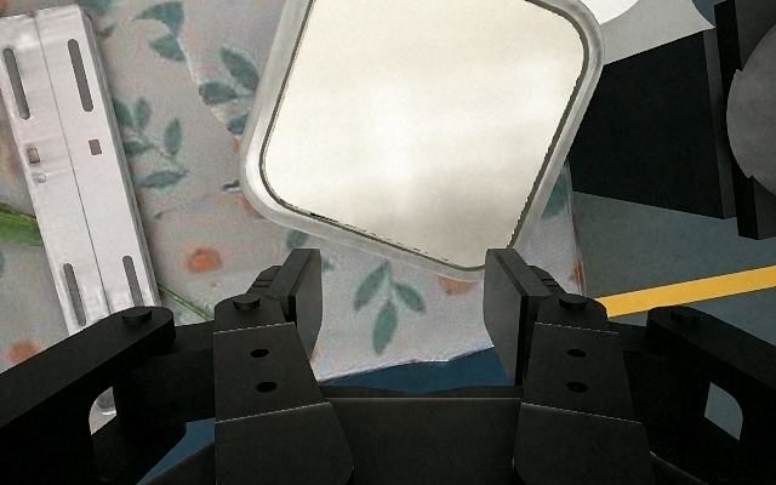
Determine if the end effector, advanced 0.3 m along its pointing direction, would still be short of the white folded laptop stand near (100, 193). no
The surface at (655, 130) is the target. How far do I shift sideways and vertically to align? 0.232 m to the right and 0.014 m up
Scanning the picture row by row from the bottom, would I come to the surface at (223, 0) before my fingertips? no
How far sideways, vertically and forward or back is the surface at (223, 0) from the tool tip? 0.115 m to the left, 0.107 m up and 0.263 m forward
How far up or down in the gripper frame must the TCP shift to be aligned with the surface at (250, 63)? 0.066 m up
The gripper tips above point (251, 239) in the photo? no
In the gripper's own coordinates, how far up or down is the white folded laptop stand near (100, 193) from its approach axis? 0.018 m down
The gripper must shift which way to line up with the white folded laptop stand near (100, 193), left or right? left
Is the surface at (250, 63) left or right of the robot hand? left
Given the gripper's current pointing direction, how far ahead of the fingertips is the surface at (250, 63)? about 0.259 m
